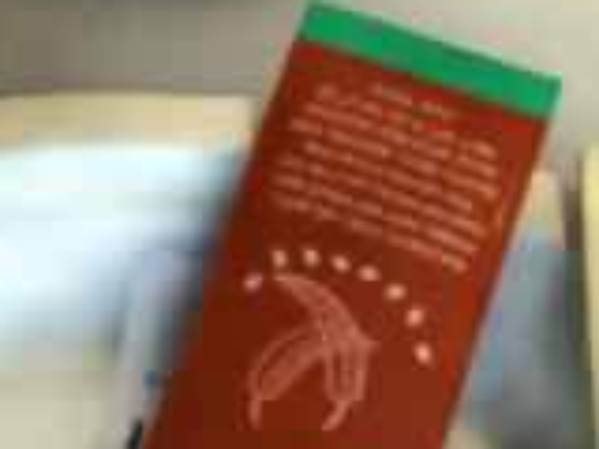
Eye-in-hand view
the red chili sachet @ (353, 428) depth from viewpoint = 24.0 cm
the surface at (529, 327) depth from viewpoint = 25.2 cm
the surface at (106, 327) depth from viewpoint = 25.8 cm
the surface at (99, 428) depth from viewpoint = 25.0 cm
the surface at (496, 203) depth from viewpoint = 24.8 cm
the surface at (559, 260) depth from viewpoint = 25.1 cm
